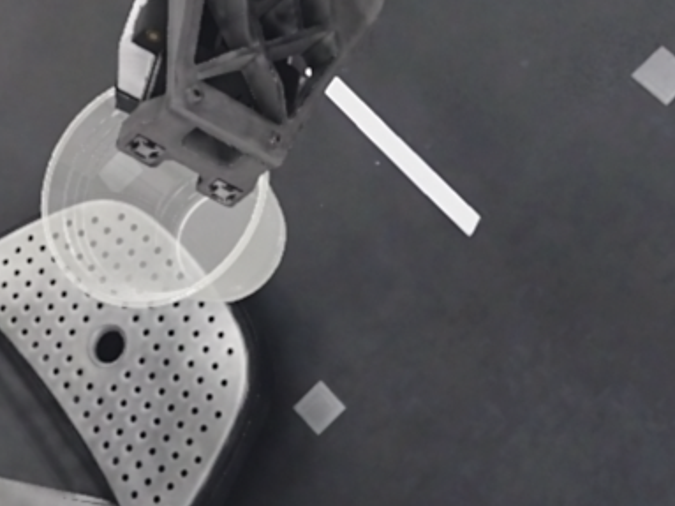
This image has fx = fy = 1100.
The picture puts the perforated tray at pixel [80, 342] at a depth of 0.519 m.
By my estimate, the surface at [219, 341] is 0.496 m from the camera.
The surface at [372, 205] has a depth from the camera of 0.527 m.
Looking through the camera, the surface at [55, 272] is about 0.535 m away.
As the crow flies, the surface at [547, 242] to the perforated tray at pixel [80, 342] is 0.221 m.
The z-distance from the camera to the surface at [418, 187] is 0.522 m.
